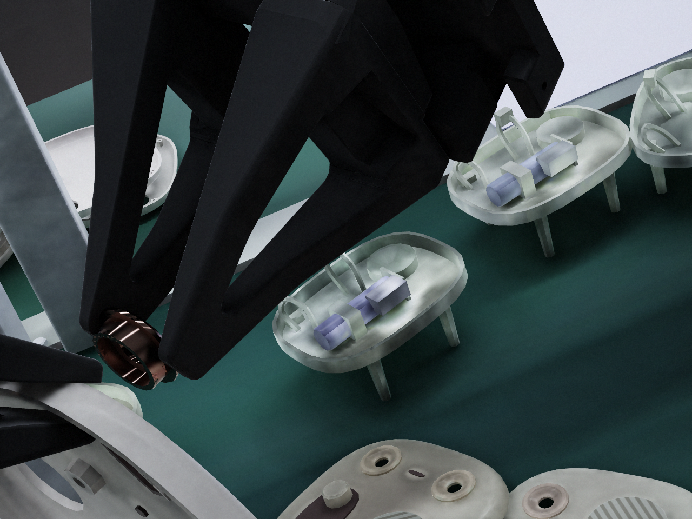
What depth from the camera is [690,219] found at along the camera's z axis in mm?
815

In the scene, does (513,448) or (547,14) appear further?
(547,14)

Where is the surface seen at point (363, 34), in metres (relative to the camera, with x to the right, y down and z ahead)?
(0.004, -0.045, 0.294)

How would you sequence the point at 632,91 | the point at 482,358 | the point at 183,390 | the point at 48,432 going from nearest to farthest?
the point at 48,432 < the point at 482,358 < the point at 183,390 < the point at 632,91

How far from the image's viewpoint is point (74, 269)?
0.85 meters

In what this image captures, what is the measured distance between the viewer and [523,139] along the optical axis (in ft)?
2.83

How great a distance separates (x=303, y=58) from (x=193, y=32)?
0.138ft

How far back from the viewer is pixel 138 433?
230 millimetres

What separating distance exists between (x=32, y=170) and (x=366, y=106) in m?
0.52

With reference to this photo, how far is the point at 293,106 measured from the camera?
0.955 feet

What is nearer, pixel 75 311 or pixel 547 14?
pixel 75 311

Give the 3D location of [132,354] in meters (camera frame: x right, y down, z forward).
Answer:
(-0.046, 0.021, 0.317)

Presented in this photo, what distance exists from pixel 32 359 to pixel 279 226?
0.69m

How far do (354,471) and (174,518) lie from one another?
0.45 m

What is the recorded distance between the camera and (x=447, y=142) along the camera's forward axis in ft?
1.10

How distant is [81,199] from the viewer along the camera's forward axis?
0.98 metres

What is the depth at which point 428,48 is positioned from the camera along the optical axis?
1.101 feet

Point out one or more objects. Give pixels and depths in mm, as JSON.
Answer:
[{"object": "dark copper eyelet", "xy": [117, 345], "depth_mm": 316}]
